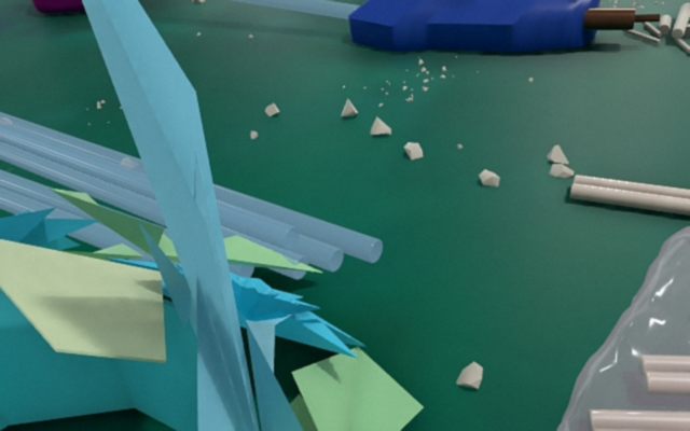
**Question:** Of pixel (659, 236) and pixel (167, 427), which is a longer way from the camera? Reply in plain English.
**Answer:** Looking at pixel (659, 236) and pixel (167, 427), the one further back is pixel (659, 236).

**Question:** Of the light blue stick at (137, 180) and pixel (380, 318), which is a longer way from the camera? Reply in plain English.
**Answer:** Looking at the light blue stick at (137, 180) and pixel (380, 318), the one further back is the light blue stick at (137, 180).

**Question:** Of pixel (146, 162) and pixel (647, 198), which is a longer way from the camera? Reply in plain English.
**Answer:** Looking at pixel (146, 162) and pixel (647, 198), the one further back is pixel (647, 198).

**Question:** Of pixel (315, 55) and pixel (125, 72), which is a longer way from the camera? Reply in plain English.
**Answer:** Looking at pixel (315, 55) and pixel (125, 72), the one further back is pixel (315, 55).

**Question:** Pixel (125, 72) from pixel (315, 55), distance, in centimetres? Reply in plain English.
**Answer:** The segment joining pixel (125, 72) and pixel (315, 55) has a length of 25.8 centimetres.

**Question:** Between pixel (146, 162) and the light blue stick at (137, 180), what's the distance, in centimetres? Reply in plain English.
**Answer:** The distance separating pixel (146, 162) and the light blue stick at (137, 180) is roughly 15.2 centimetres.

